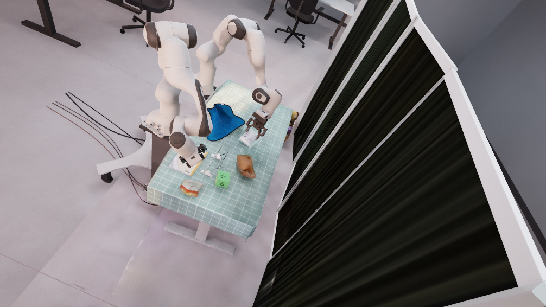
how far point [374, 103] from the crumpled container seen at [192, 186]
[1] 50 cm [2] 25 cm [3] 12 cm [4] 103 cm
[4]

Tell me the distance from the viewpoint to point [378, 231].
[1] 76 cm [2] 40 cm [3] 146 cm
[1]

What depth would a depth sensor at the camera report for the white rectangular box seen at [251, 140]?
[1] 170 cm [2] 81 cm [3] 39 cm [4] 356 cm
[1]

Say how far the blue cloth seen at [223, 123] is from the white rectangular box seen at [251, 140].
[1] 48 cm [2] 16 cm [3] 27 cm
[3]

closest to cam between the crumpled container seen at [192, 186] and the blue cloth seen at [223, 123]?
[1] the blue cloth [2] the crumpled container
[2]

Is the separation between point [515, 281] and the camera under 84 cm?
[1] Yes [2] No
[1]

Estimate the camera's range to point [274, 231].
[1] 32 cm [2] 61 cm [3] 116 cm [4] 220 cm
[4]

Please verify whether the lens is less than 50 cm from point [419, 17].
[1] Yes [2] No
[2]

